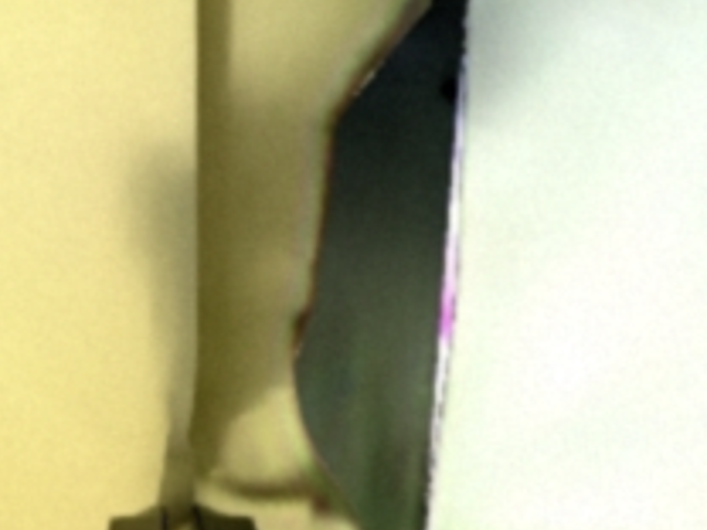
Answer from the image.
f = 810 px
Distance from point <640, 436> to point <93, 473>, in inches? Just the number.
9.7
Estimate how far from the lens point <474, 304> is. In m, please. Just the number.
0.349
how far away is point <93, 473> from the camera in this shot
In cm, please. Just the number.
23.8
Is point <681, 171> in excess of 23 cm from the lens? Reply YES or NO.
YES
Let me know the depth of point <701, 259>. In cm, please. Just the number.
35.7
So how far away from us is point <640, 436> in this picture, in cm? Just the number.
39.5
